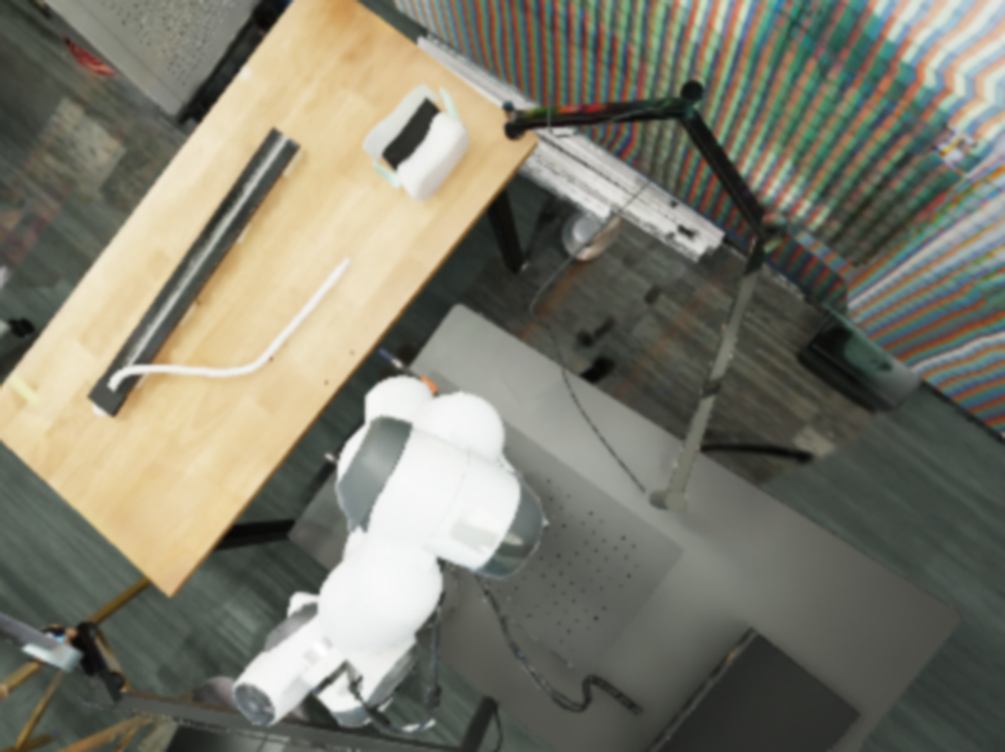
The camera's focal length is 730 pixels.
Question: Let me know whether the headset exceeds 10 cm in width.
Answer: yep

Question: From where this photo was taken, how far away is the laptop? Answer in a sentence.
Answer: The camera's distance to the laptop comes out to 135 cm.

